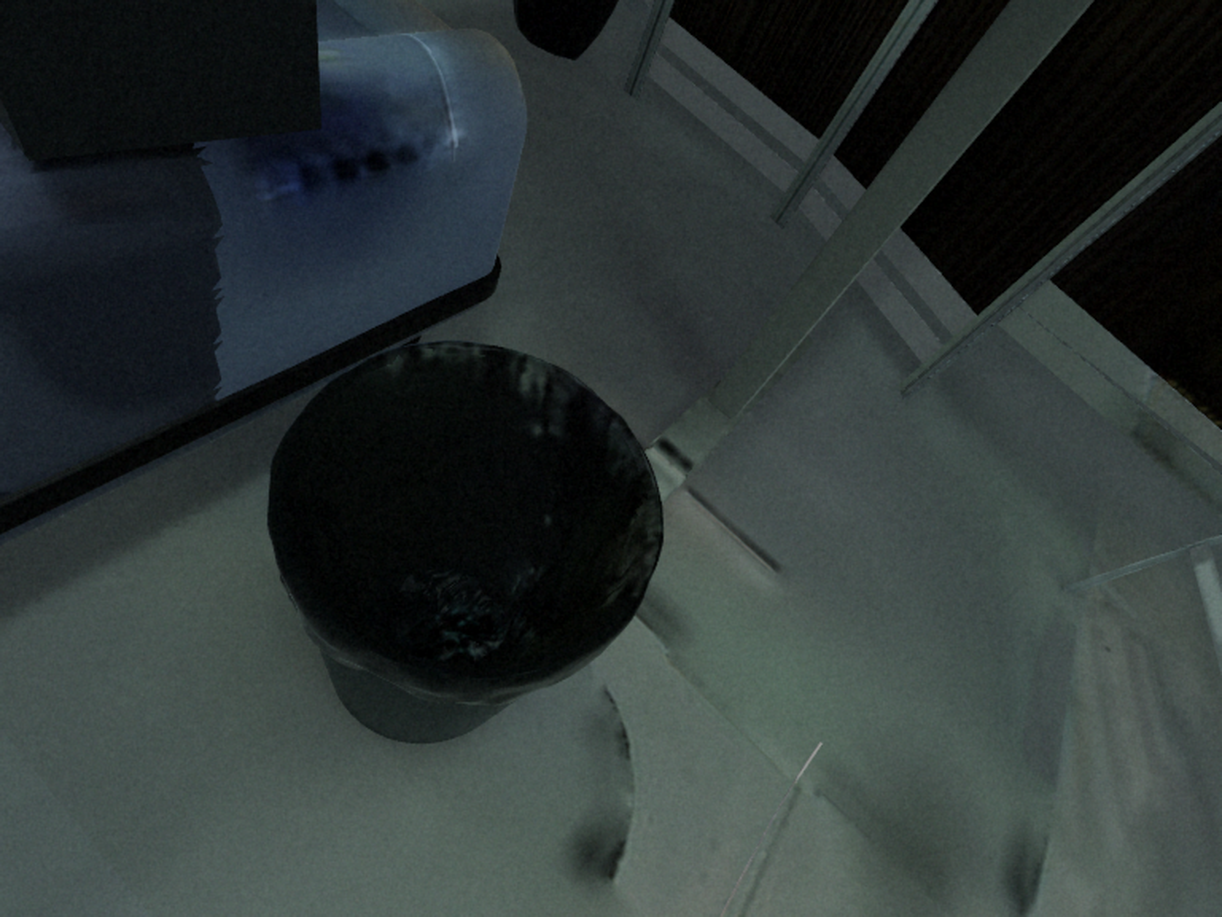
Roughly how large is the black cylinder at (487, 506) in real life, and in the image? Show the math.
Actual span: about 23.4 cm
Endpoints: (296, 612), (629, 429)
Span in pixels = sqrt((629 - 296)^2 + (612 - 429)^2) = 380 px
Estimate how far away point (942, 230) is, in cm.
105.5
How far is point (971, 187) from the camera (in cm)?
100.3
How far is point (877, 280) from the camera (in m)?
1.172
